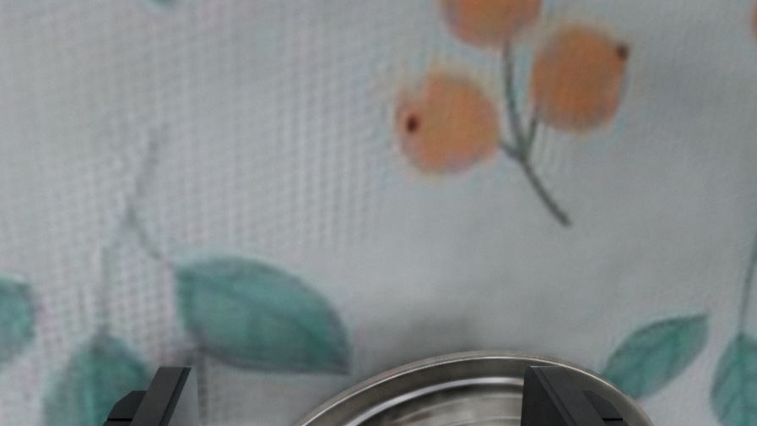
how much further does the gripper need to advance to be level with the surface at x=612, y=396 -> The forward offset of the surface at x=612, y=396 from the gripper's fingertips along the approach axis is 2.7 cm.
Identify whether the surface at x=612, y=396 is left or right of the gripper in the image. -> To line up with the surface at x=612, y=396, the gripper must shift right.
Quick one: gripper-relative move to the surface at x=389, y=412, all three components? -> In the end effector's own frame, reaching the surface at x=389, y=412 takes a move of 0.8 cm to the right, 1.0 cm down and 1.5 cm forward.
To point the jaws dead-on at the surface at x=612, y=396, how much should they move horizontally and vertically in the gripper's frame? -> To line the gripper up with the surface at x=612, y=396 in its own frame, it should move 6.5 cm to the right and 1.3 cm down.
